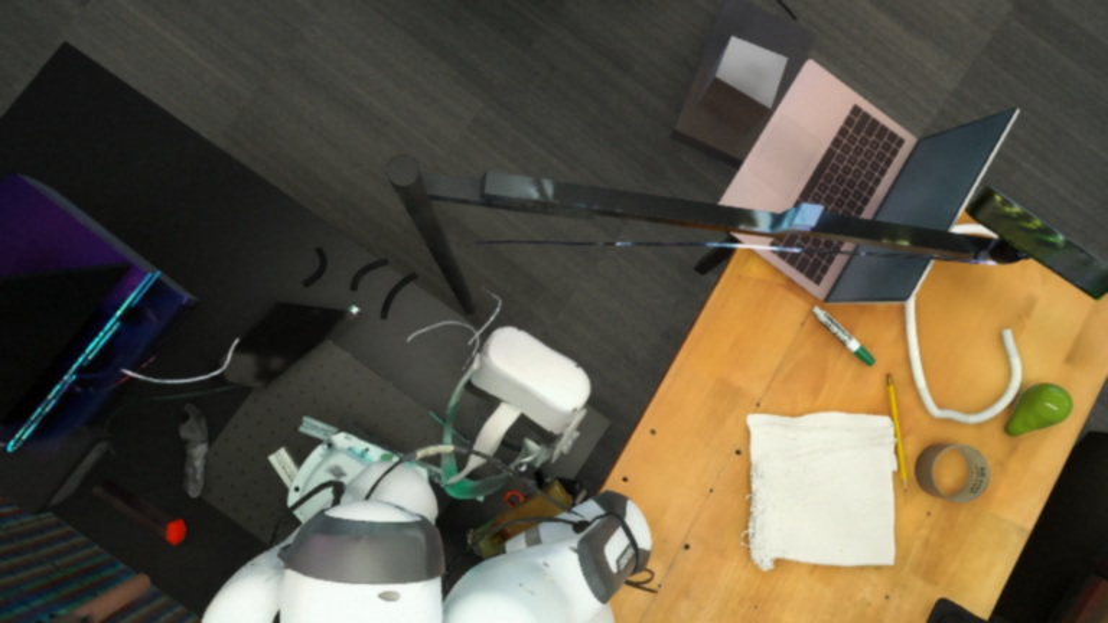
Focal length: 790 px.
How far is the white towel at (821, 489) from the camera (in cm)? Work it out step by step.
Real size ≈ 22.2 cm
Opposite edges: (821, 412), (821, 564)
Size in the image = 564 - 412 = 152 px
Depth = focal length · real size / size in the image = 790 · 22.2 / 152 = 115.4 cm
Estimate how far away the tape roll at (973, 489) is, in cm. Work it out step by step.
Real size ≈ 8.4 cm
Opposite edges: (949, 500), (955, 444)
Size in the image = √((955 - 949)² + (500 - 444)²) = 56 px
Depth = focal length · real size / size in the image = 790 · 8.4 / 56 = 118.5 cm
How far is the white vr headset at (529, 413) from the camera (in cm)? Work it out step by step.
Real size ≈ 17.4 cm
Opposite edges: (464, 374), (569, 438)
Size in the image = √((569 - 464)² + (438 - 374)²) = 123 px
Depth = focal length · real size / size in the image = 790 · 17.4 / 123 = 111.8 cm
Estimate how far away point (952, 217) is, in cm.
101.7
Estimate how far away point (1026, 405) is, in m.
1.17
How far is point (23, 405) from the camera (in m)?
1.14
